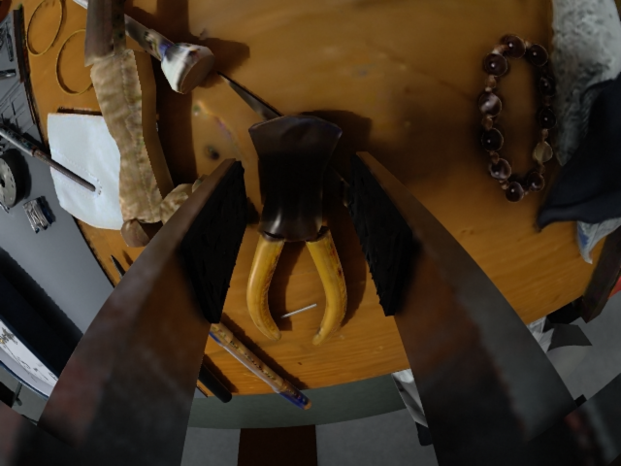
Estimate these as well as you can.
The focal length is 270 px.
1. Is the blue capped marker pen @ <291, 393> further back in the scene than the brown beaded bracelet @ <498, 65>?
yes
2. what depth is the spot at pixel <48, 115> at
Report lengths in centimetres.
approx. 7.4cm
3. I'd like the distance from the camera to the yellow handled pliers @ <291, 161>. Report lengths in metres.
approx. 0.087m
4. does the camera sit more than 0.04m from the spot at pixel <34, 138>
yes
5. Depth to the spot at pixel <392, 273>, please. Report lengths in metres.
approx. 0.051m
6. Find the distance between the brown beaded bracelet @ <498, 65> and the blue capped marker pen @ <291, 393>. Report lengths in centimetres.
approx. 22.7cm
